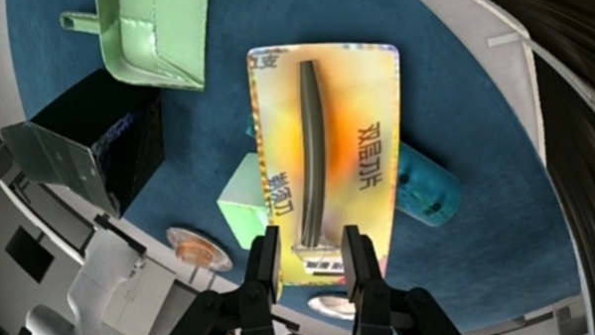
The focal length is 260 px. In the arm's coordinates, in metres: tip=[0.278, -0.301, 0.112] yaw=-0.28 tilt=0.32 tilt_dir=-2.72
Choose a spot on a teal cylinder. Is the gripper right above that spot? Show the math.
Teal cylinder: at (434, 206)
Spot straight below the gripper: (319, 217)
Gap right in the image ≈ 0.081 m
Gap up in the image ≈ -0.015 m, after correcting for the viewing angle (in raw pixels, the point is above the landing spot)
Image right, in the arm's axes = (cos(yaw), sin(yaw)) = (cos(-0.28), sin(-0.28)) = (0.961, -0.276)
Image up, in the arm's axes = (-sin(yaw), cos(yaw)) = (0.276, 0.961)
Move = gap right × image right + gap up × image up = 0.081 × (0.961, -0.276) + (-0.015) × (0.276, 0.961) = (0.074, -0.037) m
Goal = tip + move = (0.278, -0.301) + (0.074, -0.037) = (0.352, -0.338) m
Length of the move = √(0.074² + (-0.037)²) = 0.083 m
Lined up (within 0.02 m)? 0.083 ≥ 0.02, so no
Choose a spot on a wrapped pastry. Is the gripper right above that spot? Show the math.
Wrapped pastry: at (183, 254)
Spot straight below the gripper: (319, 217)
Gap right in the image ≈ -0.230 m
Gap up in the image ≈ -0.254 m
Image right, in the arm's axes = (cos(yaw), sin(yaw)) = (cos(-0.28), sin(-0.28)) = (0.961, -0.276)
Image up, in the arm's axes = (-sin(yaw), cos(yaw)) = (0.276, 0.961)
Move = gap right × image right + gap up × image up = -0.230 × (0.961, -0.276) + (-0.254) × (0.276, 0.961) = (-0.291, -0.181) m
Goal = tip + move = (0.278, -0.301) + (-0.291, -0.181) = (-0.013, -0.482) m
Length of the move = √((-0.291)² + (-0.181)²) = 0.343 m
Lined up (within 0.02 m)? 0.343 ≥ 0.02, so no
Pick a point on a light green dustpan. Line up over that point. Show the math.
Light green dustpan: at (168, 34)
Spot straight below the gripper: (319, 217)
Gap right in the image ≈ -0.144 m
Gap up in the image ≈ 0.084 m
Image right, in the arm's axes = (cos(yaw), sin(yaw)) = (cos(-0.28), sin(-0.28)) = (0.961, -0.276)
Image up, in the arm's axes = (-sin(yaw), cos(yaw)) = (0.276, 0.961)
Move = gap right × image right + gap up × image up = -0.144 × (0.961, -0.276) + 0.084 × (0.276, 0.961) = (-0.115, 0.120) m
Goal = tip + move = (0.278, -0.301) + (-0.115, 0.120) = (0.163, -0.181) m
Length of the move = √((-0.115)² + 0.120²) = 0.166 m
Lined up already (within 0.02 m)? 0.166 ≥ 0.02, so no
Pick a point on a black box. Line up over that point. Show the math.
Black box: at (88, 153)
Spot straight below the gripper: (319, 217)
Gap right in the image ≈ -0.172 m
Gap up in the image ≈ 0.030 m
Image right, in the arm's axes = (cos(yaw), sin(yaw)) = (cos(-0.28), sin(-0.28)) = (0.961, -0.276)
Image up, in the arm's axes = (-sin(yaw), cos(yaw)) = (0.276, 0.961)
Move = gap right × image right + gap up × image up = -0.172 × (0.961, -0.276) + 0.030 × (0.276, 0.961) = (-0.157, 0.076) m
Goal = tip + move = (0.278, -0.301) + (-0.157, 0.076) = (0.121, -0.225) m
Length of the move = √((-0.157)² + 0.076²) = 0.174 m
Lined up already (within 0.02 m)? 0.174 ≥ 0.02, so no
